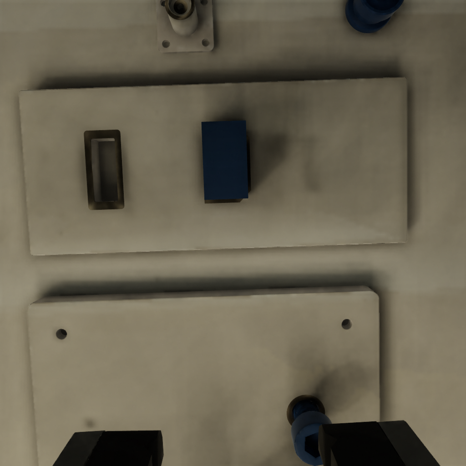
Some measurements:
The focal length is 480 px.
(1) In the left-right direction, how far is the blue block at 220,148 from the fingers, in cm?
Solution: About 0.5 cm left, I think.
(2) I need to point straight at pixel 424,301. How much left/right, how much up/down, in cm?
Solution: The move is 6.3 cm right and 1.2 cm up.
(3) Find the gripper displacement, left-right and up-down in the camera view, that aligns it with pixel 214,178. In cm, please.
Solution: Shift it 0.6 cm left and 5.2 cm up.
